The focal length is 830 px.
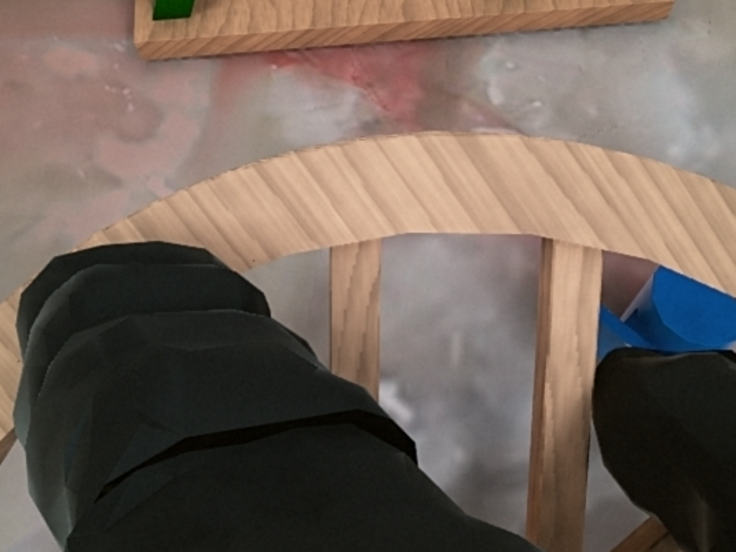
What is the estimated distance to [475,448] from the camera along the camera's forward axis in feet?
0.79

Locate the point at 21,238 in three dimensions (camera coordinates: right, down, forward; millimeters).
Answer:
(-111, -12, 271)

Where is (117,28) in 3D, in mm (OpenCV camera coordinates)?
(-89, -88, 301)

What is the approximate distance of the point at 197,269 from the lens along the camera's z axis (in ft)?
0.24

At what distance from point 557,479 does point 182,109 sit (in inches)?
8.46

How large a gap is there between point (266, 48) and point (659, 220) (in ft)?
0.70

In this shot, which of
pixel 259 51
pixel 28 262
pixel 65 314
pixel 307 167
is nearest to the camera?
pixel 65 314

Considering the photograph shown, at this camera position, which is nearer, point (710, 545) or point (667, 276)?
point (710, 545)

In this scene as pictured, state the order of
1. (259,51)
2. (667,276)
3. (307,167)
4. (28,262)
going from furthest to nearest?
(259,51), (28,262), (667,276), (307,167)

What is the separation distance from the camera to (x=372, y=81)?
28.8 centimetres

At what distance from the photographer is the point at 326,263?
0.864 ft

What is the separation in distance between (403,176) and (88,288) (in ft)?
0.15

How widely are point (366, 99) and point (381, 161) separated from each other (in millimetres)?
192

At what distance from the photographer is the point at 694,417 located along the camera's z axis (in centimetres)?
9.3

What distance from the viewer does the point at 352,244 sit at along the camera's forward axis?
0.341ft

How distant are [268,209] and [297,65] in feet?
0.66

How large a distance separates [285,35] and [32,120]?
91 mm

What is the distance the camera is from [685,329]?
0.20 m

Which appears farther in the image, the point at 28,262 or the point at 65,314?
the point at 28,262

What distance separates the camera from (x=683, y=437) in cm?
9.3

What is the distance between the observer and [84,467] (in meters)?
0.05

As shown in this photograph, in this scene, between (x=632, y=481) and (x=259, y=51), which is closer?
(x=632, y=481)

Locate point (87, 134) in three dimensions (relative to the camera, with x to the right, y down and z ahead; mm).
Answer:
(-94, -48, 285)
